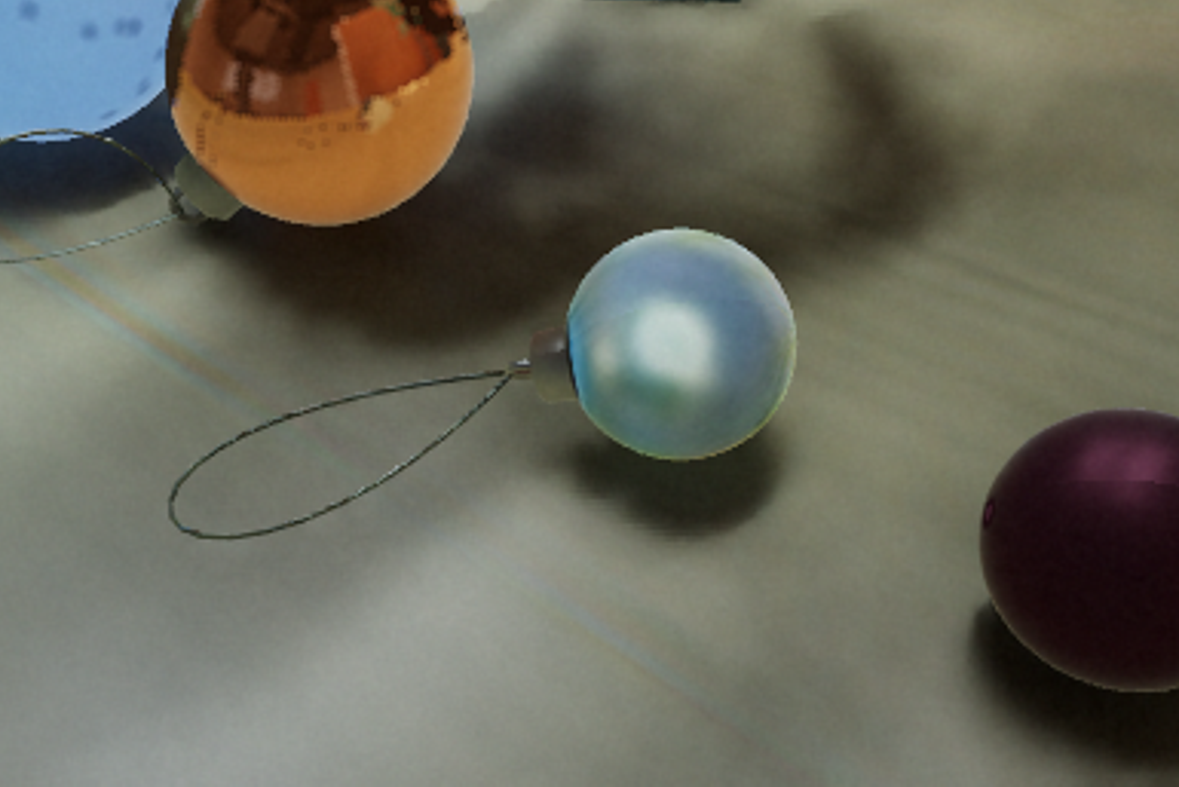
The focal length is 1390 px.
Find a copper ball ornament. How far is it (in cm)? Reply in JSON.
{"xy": [280, 78], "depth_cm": 18.9}
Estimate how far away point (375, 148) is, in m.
0.20
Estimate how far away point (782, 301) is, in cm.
16.0
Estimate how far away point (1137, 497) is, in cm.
12.5
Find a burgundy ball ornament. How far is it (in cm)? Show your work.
Location: (1067, 528)
Opposite edges: (1126, 408), (1126, 692)
Size in the image = 692 − 408 = 284 px
Physical size ≈ 2.7 cm
Depth = focal length × physical size ÷ size in the image = 1390 × 2.7 ÷ 284 = 13.2 cm
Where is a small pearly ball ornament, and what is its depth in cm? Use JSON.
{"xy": [715, 341], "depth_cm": 15.3}
